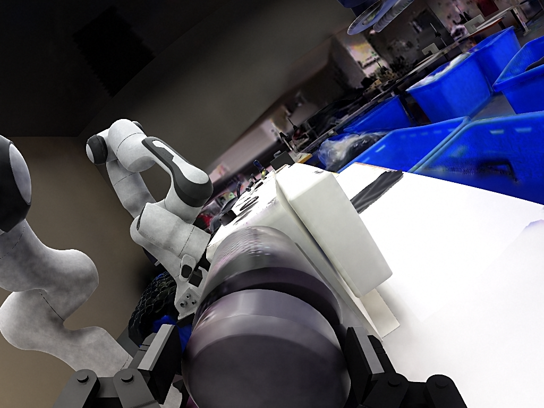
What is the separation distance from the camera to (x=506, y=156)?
0.955m

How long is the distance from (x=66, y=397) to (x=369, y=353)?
0.398 ft

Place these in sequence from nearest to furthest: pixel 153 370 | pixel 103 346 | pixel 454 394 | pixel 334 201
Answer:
pixel 454 394 < pixel 153 370 < pixel 334 201 < pixel 103 346

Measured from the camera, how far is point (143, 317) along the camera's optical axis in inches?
56.67

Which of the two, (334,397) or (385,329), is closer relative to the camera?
(334,397)

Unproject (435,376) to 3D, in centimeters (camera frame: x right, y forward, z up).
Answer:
(6.3, 8.1, -6.6)

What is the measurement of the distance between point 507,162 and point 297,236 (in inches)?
49.71

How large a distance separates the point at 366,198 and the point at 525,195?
0.881 m

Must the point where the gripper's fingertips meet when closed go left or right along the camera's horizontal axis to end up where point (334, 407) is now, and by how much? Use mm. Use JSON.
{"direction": "right", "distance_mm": 38}

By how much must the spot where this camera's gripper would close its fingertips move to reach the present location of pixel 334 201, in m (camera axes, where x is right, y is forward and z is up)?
(0.072, 0.164, 0.071)

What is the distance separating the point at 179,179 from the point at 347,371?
0.575 m

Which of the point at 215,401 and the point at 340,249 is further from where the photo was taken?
the point at 340,249

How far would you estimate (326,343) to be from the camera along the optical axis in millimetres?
117

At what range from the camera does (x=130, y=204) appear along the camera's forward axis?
89.4cm

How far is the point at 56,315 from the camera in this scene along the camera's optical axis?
38.1 centimetres

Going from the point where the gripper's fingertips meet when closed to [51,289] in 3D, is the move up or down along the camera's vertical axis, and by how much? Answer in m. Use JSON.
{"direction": "down", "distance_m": 0.077}

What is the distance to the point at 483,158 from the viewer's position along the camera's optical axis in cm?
108.6

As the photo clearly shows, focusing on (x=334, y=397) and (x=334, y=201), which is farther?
(x=334, y=201)

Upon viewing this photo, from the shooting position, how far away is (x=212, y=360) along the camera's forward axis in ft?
0.387

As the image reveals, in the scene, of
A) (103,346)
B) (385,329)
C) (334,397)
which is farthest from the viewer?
(103,346)

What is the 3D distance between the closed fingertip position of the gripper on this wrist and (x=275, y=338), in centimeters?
2.5

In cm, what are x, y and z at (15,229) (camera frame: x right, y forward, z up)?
(-35.7, 27.4, -3.5)

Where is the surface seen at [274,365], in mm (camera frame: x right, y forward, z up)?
(1, 115, -75)

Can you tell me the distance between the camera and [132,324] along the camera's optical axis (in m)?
1.548

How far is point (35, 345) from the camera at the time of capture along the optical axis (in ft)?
1.098

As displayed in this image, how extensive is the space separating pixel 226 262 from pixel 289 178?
224 millimetres

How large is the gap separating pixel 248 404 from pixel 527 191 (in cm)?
141.8
